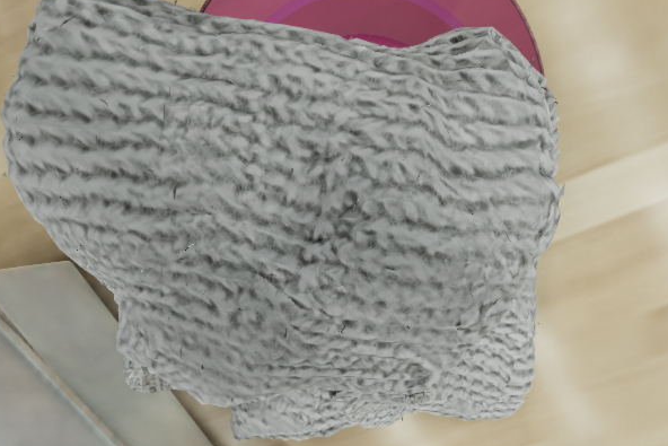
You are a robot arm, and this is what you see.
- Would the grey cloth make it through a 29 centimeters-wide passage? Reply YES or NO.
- YES
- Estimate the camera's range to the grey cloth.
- approximately 6.6 centimeters
